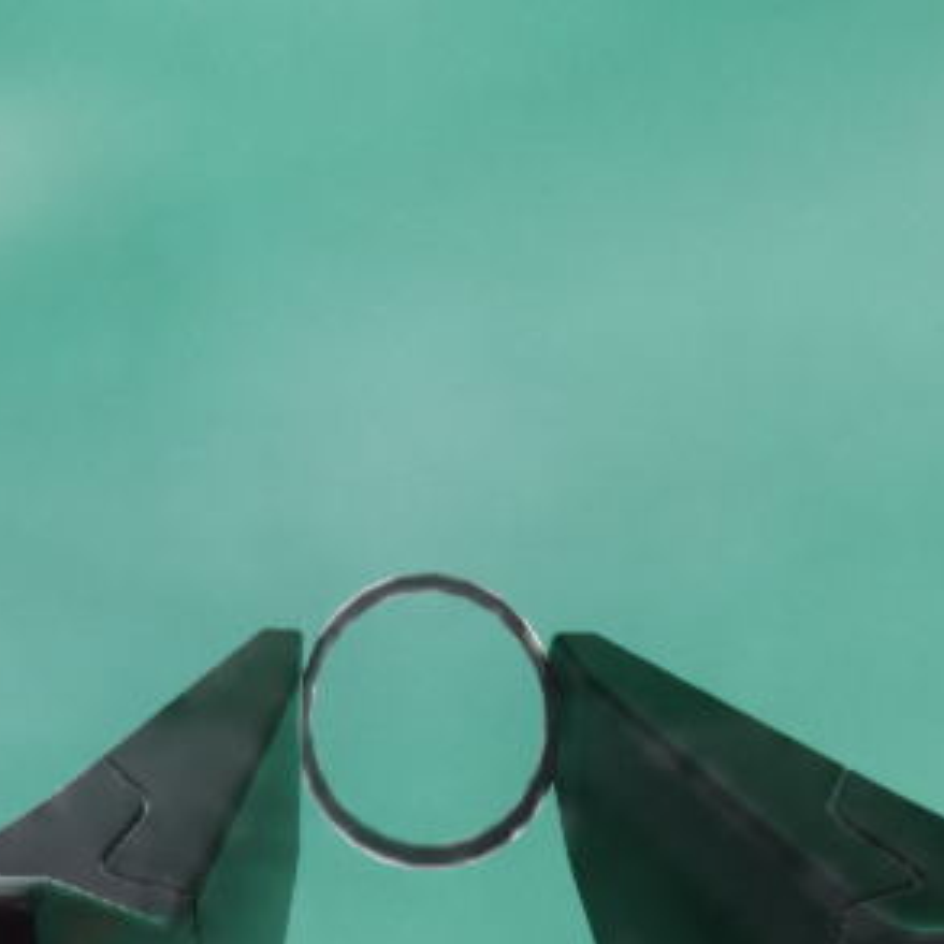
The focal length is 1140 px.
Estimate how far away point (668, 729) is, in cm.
8.1
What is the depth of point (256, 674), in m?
0.093
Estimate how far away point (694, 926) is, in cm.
7.5
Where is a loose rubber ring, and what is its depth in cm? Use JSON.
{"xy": [410, 852], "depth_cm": 10.8}
